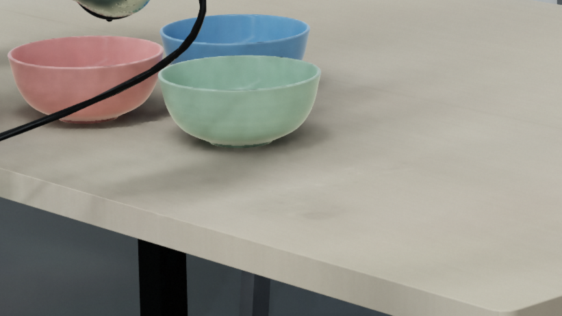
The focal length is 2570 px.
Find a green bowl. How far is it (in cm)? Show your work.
Location: (258, 100)
Endpoints: (164, 101), (314, 101)
Size in the image = 314 - 164 = 150 px
Physical size ≈ 12.1 cm
Depth = focal length * physical size / size in the image = 2570 * 12.1 / 150 = 207.3 cm
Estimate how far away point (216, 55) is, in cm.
221.1
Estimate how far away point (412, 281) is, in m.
1.72
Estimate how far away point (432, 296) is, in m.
1.69
